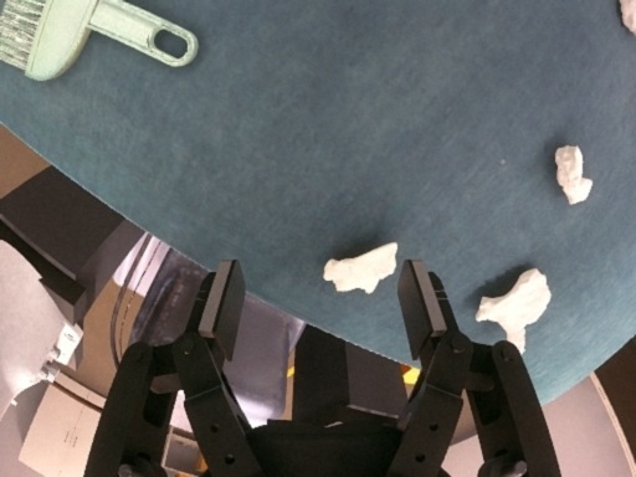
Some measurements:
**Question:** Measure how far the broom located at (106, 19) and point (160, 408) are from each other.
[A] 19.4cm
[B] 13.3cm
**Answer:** A

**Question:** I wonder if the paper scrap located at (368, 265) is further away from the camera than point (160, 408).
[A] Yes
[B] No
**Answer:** A

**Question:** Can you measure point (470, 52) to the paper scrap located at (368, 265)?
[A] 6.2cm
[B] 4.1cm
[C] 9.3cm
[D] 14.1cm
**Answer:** D

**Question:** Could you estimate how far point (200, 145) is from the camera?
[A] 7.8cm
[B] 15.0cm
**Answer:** B

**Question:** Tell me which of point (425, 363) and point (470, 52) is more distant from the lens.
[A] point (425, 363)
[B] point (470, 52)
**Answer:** B

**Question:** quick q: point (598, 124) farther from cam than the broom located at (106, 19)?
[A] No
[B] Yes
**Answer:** B

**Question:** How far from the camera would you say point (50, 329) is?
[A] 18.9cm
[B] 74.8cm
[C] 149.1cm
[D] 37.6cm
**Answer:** A

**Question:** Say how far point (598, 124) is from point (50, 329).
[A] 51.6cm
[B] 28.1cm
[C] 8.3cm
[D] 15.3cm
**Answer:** A

